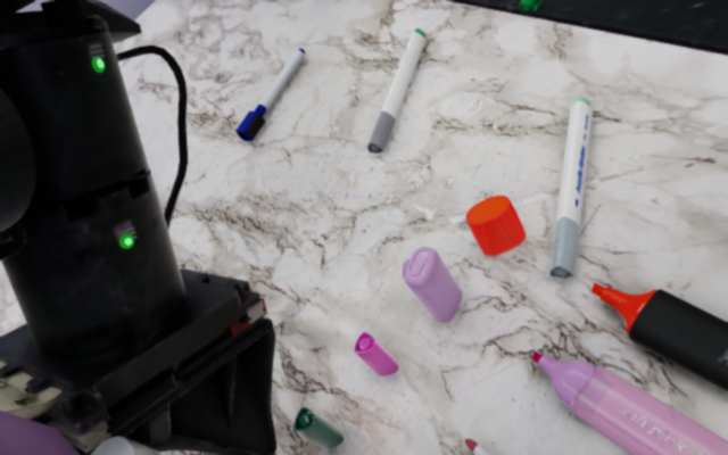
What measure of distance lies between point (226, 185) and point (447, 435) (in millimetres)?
291

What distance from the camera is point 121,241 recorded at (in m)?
0.20

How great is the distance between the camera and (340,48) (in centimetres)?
54.6

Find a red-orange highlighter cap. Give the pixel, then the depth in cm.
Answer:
(499,232), 33.0 cm

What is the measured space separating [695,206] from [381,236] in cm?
18.0

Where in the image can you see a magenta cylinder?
(367, 346)

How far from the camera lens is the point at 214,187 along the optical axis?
509 millimetres

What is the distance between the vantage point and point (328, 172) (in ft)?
1.49

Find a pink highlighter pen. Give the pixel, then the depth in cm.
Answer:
[671,435], 24.1 cm

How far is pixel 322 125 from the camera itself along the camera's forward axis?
0.49 meters

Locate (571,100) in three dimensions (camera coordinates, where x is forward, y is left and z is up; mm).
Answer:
(387, -134, 82)

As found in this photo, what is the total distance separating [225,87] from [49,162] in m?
0.43

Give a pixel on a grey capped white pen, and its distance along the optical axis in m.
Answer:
(581, 142), 0.352 m

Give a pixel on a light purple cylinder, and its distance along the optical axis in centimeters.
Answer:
[436,294], 31.4 centimeters

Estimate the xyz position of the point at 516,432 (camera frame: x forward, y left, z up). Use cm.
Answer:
(28.4, -7.2, -9.7)

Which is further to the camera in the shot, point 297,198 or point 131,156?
point 297,198

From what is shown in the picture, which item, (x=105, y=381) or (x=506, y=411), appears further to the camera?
(x=506, y=411)

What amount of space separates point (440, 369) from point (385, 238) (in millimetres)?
102

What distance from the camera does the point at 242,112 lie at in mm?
558

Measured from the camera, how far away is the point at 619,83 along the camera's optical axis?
37.8 centimetres

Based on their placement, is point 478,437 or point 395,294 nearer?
point 478,437

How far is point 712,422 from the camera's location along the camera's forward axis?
251mm
